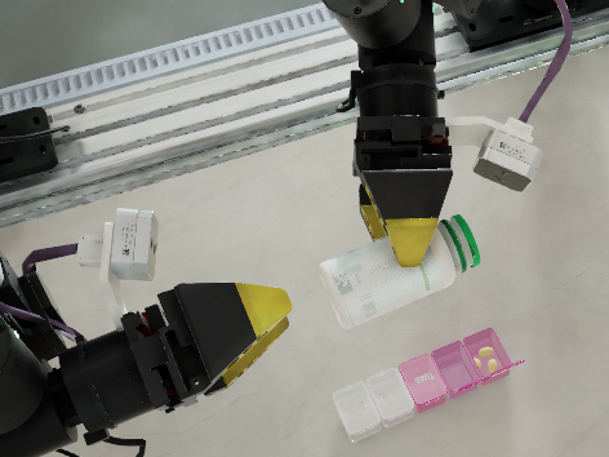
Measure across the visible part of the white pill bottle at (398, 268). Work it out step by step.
Actual size ≈ 10.7 cm
Endpoints: (329, 298), (473, 237)
Size in the image = √((473 - 329)² + (298 - 237)²) = 156 px
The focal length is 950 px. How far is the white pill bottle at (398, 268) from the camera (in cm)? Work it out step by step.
Depth = focal length × actual size / size in the image = 950 × 10.7 / 156 = 65.2 cm
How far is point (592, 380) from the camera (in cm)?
77.8
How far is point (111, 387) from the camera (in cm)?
58.2
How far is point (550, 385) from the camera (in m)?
0.78
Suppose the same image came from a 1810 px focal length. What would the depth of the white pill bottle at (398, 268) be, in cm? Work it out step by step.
Depth = focal length × actual size / size in the image = 1810 × 10.7 / 156 = 124.1 cm
